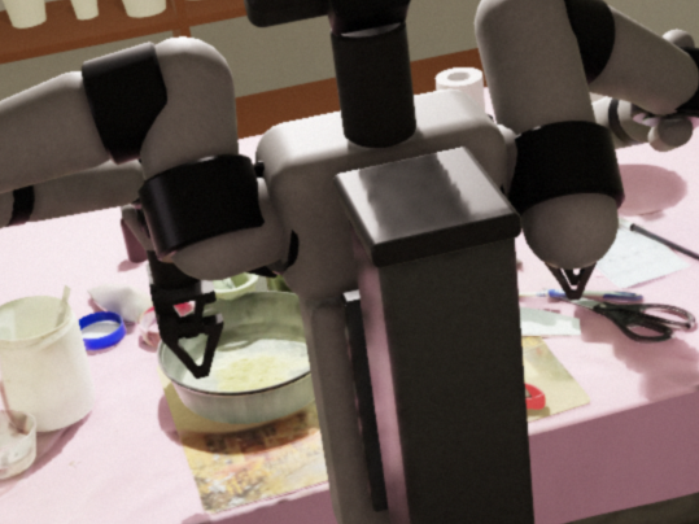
camera range to the white note paper at <636, 257> - 1.915 metres
estimated 3D distance, the white note paper at <636, 257> to the white plastic container at <55, 348> - 0.796 metres
the black scissors at <623, 315> rearward offset from the spot at <378, 488> - 0.570 metres
camera range to the spot at <265, 261> - 1.126 metres
measured depth of the spot at <138, 73> - 1.097 metres
the white paper sheet at <532, 317> depth from viewpoint - 1.805 metres
